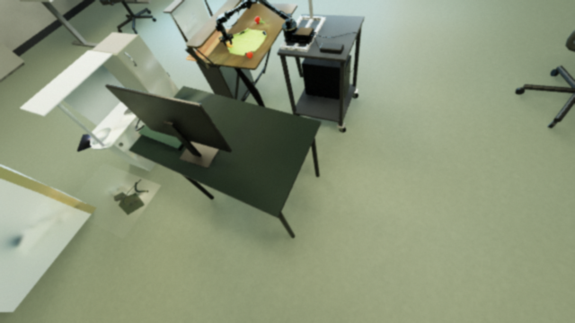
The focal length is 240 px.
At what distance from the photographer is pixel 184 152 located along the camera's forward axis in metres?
1.388

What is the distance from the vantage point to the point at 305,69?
6.297ft

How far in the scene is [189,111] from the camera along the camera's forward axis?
0.970 meters

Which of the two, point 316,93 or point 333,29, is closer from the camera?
point 333,29

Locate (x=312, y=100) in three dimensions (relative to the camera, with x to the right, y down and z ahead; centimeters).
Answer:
(22.3, -55.4, 211.9)

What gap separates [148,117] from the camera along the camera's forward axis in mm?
1210

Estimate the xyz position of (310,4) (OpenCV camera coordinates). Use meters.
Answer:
(0.157, -1.073, 1.611)

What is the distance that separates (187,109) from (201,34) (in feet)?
3.308

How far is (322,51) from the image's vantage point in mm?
1486

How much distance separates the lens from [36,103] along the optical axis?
1.512 m

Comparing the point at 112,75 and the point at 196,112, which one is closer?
the point at 196,112

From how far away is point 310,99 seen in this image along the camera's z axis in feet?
6.984

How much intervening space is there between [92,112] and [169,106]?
55.62 inches

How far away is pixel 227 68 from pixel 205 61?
43.0cm

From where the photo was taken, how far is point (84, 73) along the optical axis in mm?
1606

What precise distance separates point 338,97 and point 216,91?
1195 mm

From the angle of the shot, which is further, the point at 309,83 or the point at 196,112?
the point at 309,83
